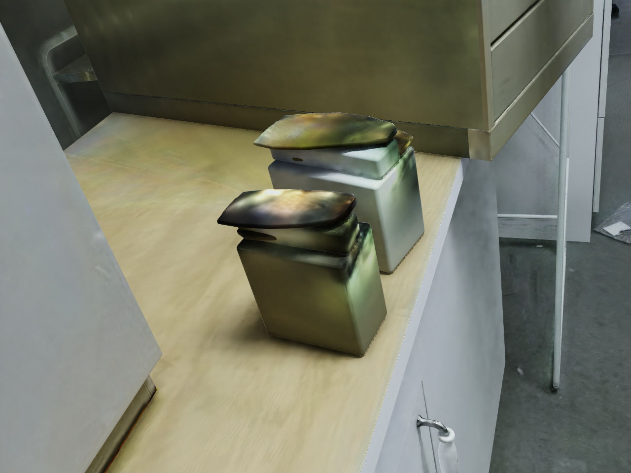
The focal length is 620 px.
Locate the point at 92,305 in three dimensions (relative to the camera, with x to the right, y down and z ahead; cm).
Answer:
(-14.7, 4.5, 40.7)

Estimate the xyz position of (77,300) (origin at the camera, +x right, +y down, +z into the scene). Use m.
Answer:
(-0.152, 0.041, 0.394)

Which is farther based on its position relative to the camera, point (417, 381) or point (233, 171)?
point (233, 171)

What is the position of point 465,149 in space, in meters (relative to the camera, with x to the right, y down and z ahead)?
(0.171, -0.100, 0.705)

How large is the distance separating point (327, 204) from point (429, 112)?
30.9 cm

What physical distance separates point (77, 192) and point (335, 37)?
42.5 centimetres

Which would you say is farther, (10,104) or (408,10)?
(408,10)

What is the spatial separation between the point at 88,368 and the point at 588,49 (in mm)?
1563

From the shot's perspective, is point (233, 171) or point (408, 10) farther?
point (233, 171)

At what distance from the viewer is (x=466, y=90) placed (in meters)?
0.66

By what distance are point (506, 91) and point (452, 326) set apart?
1.033 ft

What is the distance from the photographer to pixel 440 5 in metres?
0.62

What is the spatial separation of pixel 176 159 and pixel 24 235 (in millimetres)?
538

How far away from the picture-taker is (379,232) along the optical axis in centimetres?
54.7

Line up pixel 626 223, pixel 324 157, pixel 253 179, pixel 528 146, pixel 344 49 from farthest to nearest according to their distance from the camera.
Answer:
pixel 626 223 → pixel 528 146 → pixel 253 179 → pixel 344 49 → pixel 324 157

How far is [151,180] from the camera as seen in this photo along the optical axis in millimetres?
842

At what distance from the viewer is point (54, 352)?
0.38 m

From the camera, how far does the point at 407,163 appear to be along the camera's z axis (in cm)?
55.6

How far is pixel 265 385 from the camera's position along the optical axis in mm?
494

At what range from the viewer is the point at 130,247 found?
2.332 feet

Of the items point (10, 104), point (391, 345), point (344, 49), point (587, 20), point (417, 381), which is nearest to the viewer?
point (10, 104)

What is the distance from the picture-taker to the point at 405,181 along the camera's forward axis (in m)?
0.56

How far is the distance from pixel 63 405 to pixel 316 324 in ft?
0.65
